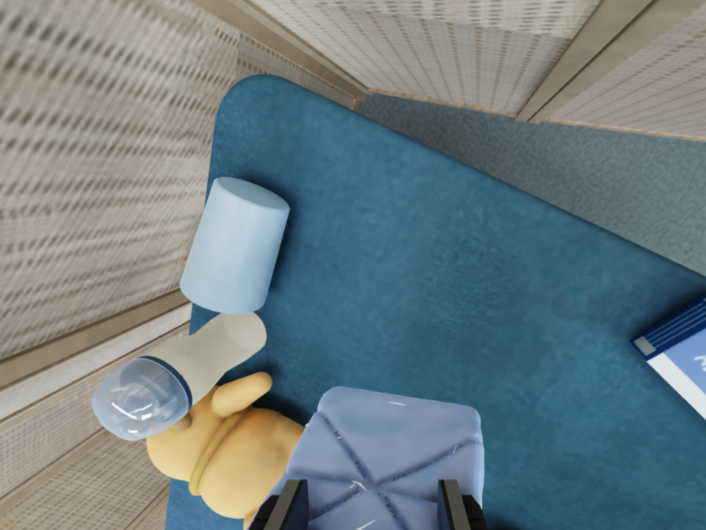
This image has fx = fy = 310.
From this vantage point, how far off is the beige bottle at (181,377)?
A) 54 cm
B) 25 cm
B)
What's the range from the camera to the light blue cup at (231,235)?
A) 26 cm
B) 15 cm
A)
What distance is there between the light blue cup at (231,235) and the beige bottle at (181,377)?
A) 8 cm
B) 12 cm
B)
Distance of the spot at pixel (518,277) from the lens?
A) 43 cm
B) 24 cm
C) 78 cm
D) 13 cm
B)
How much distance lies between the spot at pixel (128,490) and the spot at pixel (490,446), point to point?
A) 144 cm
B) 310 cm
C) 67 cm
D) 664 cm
A)
